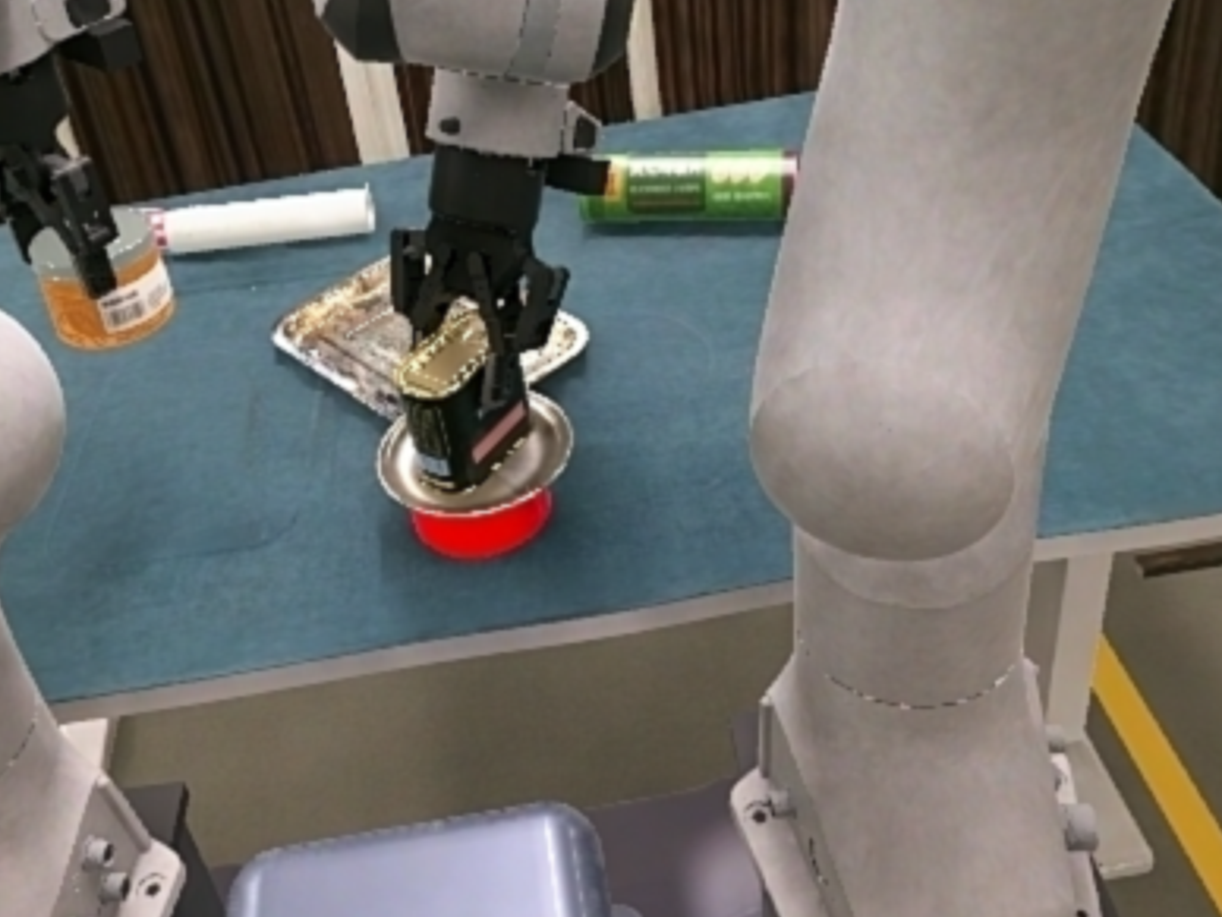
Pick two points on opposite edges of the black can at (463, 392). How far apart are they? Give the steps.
Real span ≈ 11.5 cm
Opposite edges: (444, 321), (487, 482)
Span in the image = √((487 − 444)² + (482 − 321)²) = 167 px
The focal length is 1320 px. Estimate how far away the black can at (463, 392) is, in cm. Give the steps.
Distance = focal length × real span / span in the image = 1320 × 11.5 / 167 = 90.9 cm
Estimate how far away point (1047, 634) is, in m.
1.465
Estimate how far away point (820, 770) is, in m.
0.651
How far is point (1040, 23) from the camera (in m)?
0.415
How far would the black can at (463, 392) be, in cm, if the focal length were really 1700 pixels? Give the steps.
Distance = focal length × real span / span in the image = 1700 × 11.5 / 167 = 117.1 cm
